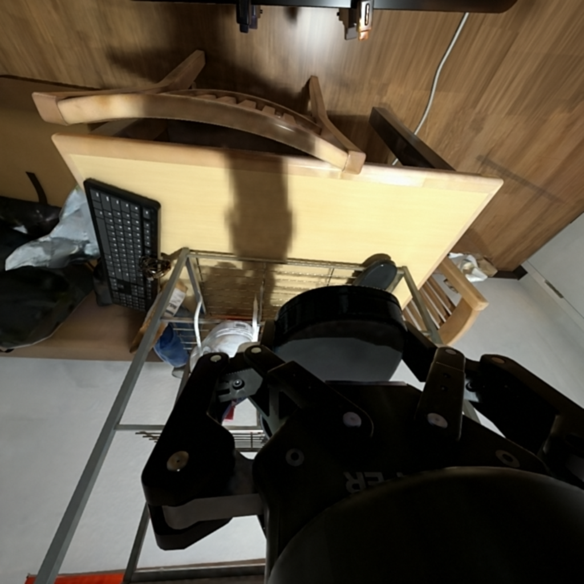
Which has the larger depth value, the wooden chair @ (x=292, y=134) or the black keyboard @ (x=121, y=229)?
The black keyboard

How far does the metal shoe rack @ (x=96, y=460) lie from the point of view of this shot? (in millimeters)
320 millimeters

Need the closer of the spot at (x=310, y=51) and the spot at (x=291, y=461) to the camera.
The spot at (x=291, y=461)

